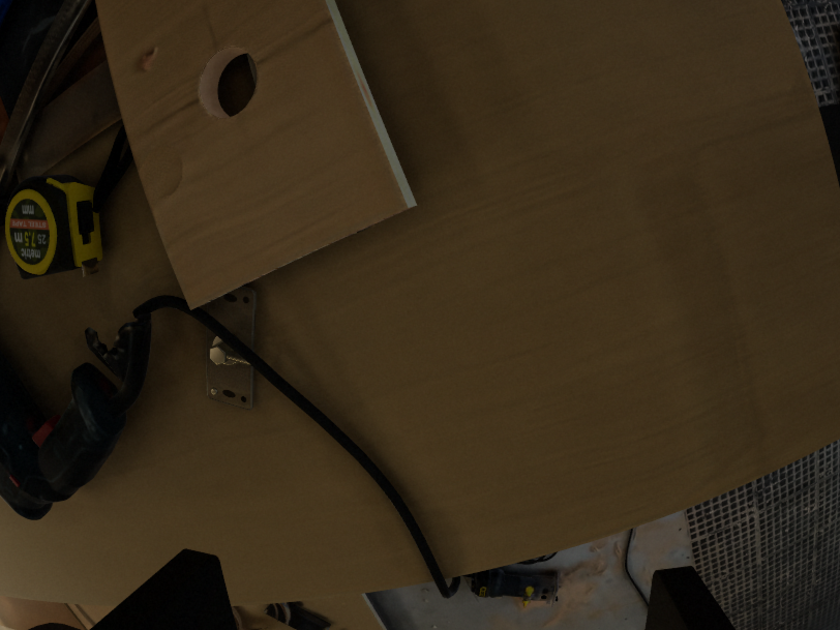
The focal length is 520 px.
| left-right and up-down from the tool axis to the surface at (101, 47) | 27 centimeters to the left, then 23 centimeters up. |
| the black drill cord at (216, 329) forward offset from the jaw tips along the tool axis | 18 centimeters. |
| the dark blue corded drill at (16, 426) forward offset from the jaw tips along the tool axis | 18 centimeters. |
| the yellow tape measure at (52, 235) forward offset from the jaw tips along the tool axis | 15 centimeters. |
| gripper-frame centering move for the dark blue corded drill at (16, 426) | 35 centimeters to the left, then 5 centimeters down. |
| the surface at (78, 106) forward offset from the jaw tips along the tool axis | 17 centimeters. |
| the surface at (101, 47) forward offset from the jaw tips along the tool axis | 18 centimeters. |
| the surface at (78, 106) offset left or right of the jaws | 27 centimeters to the left. |
